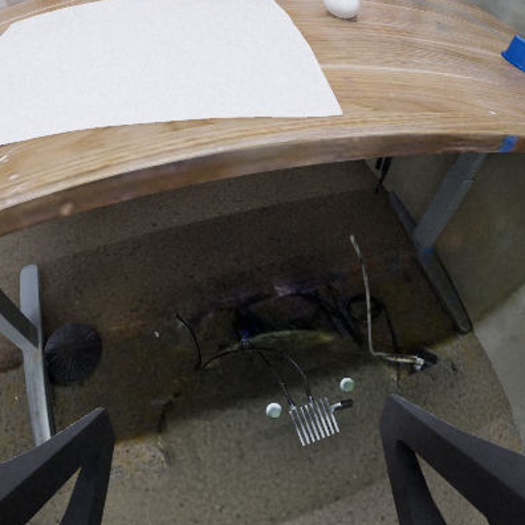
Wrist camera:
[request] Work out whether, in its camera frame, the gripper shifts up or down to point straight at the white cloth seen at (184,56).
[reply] Nudge it up.
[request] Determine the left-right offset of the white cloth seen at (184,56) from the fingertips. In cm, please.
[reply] Something like 5.3cm left.
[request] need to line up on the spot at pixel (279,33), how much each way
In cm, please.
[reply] The move is 3.9cm right and 20.1cm up.
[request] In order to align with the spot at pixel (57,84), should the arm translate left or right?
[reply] Left, judging by the image.
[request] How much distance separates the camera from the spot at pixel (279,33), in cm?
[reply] Depth: 31.3cm.
